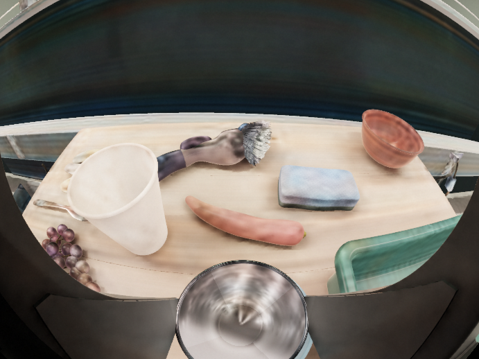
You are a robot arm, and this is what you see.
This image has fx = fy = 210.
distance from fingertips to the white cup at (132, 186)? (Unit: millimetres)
185 millimetres.
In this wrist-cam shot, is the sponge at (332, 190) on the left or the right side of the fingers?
Right.
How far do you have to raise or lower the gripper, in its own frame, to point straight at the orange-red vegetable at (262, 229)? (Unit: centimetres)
Down: 1.3 centimetres.
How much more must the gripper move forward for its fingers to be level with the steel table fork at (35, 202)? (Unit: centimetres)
15.6 centimetres.
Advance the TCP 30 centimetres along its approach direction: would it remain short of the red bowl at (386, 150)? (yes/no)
No.
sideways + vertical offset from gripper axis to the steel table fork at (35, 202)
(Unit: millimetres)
Left: 353 millimetres / down: 16 millimetres.
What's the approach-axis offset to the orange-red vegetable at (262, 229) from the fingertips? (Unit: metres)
0.126 metres.
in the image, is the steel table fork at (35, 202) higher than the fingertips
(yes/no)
Yes.
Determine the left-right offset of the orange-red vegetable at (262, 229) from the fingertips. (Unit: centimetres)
Right: 2.8 centimetres.
